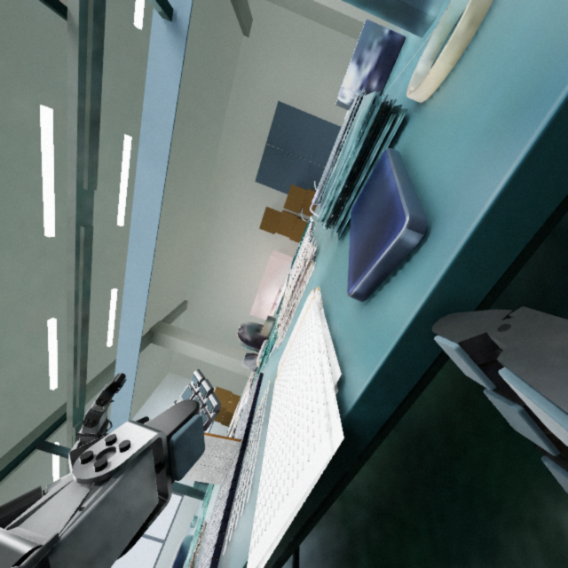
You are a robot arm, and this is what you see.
spatial distance the dark blue phone near (x=396, y=221) to the black slotted tray near (x=247, y=422):
62.3 cm.
closer: the black slotted tray near (x=247, y=422) or the dark blue phone near (x=396, y=221):
The dark blue phone.
distance the white panel near (x=308, y=426) to the spot at pixel (x=487, y=141):
20.8 cm.
distance from camera to the spot at pixel (x=477, y=444):
75.4 cm.
Euclidean the cream tape roll near (x=420, y=91)–the spot at pixel (x=390, y=529):
144.2 cm.
lens-to-cream tape roll near (x=420, y=91) distance:
21.4 cm.
